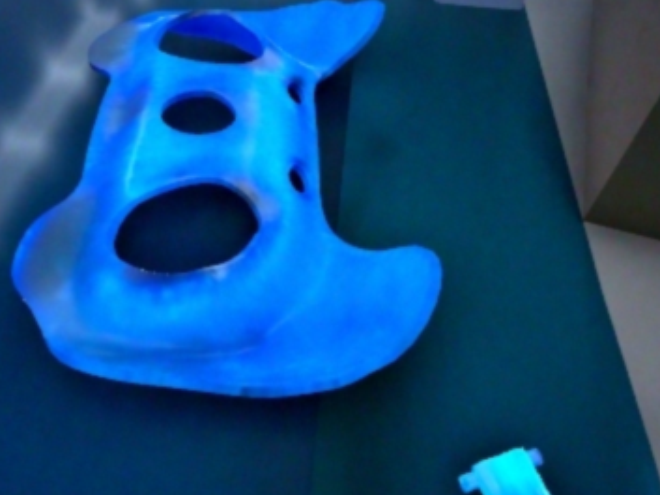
1. In terms of distance from the camera, by what margin does the spot at [51, 170] exceed the blue controller shell @ [322, 292]? Measure in millimetres.
around 33 millimetres
2. Calculate the distance from the blue controller shell @ [322, 292] to the spot at [51, 170]. Measure in millimetres.
around 90 millimetres
3. Roughly how far is the spot at [543, 189] from the spot at [58, 8] in the actual scene? Measure in millimetres.
around 189 millimetres
4. Estimate the camera's range to the spot at [234, 316]. Measure in millimetres.
around 133 millimetres
5. What's the depth of the spot at [543, 189] in this frame? Measure in millimetres.
around 174 millimetres
6. Distance from camera: which is greater, the spot at [23, 361] or the spot at [58, 8]?
the spot at [58, 8]
